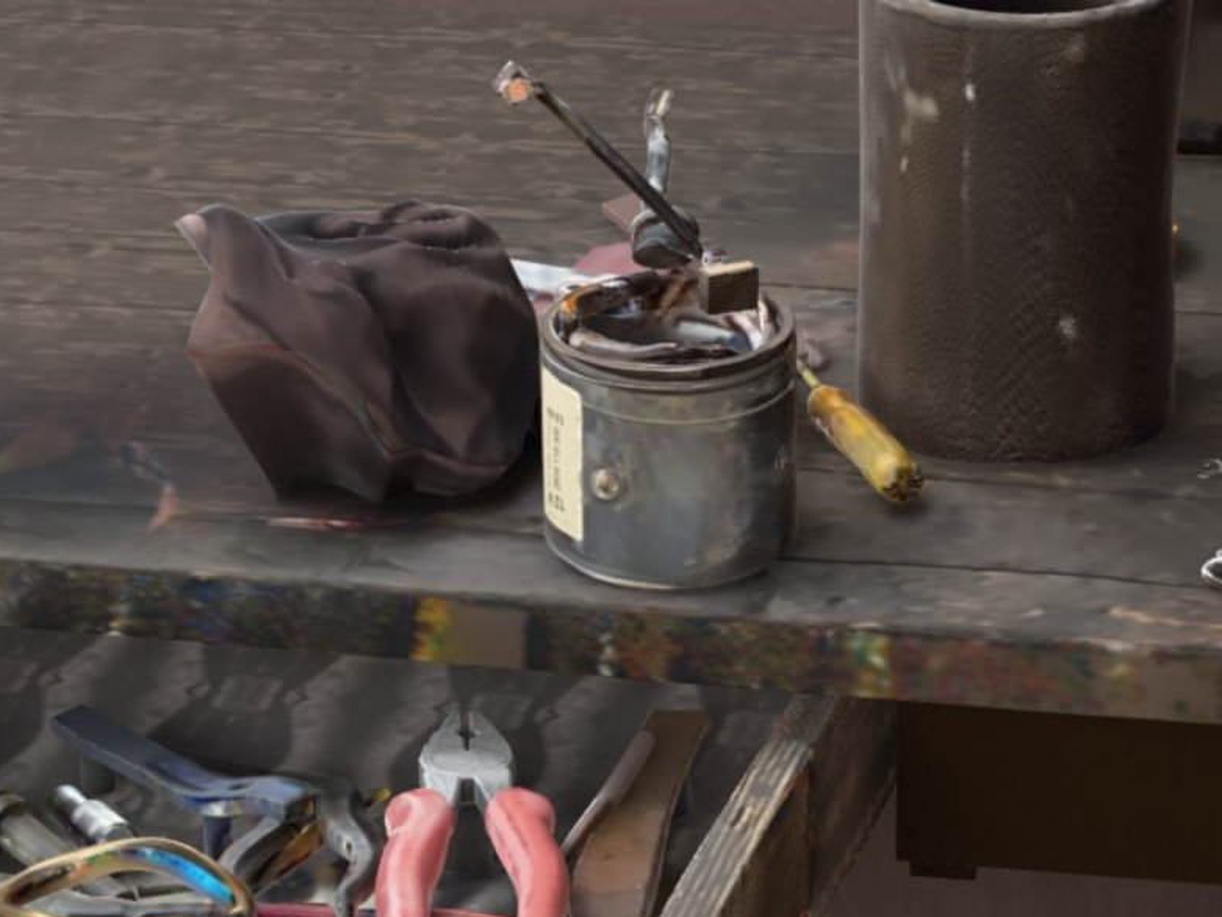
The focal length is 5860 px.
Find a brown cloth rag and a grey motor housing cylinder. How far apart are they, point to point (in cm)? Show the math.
Brown cloth rag: pixel (442, 307), depth ≈ 197.7 cm
Grey motor housing cylinder: pixel (654, 432), depth ≈ 188.4 cm
Difference in the image plane ≈ 8.3 cm
Depth difference = 197.7 - 188.4 = 9.3 cm
Distance = √(difference in the image plane² + depth difference²) = √(8.3² + 9.3²) = 12.5 cm
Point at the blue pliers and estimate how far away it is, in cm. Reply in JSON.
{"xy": [309, 794], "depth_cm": 191.8}
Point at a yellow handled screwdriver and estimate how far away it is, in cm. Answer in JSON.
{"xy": [902, 478], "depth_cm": 195.9}
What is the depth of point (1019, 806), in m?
1.975
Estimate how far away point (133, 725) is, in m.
2.070
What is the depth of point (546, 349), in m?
1.903
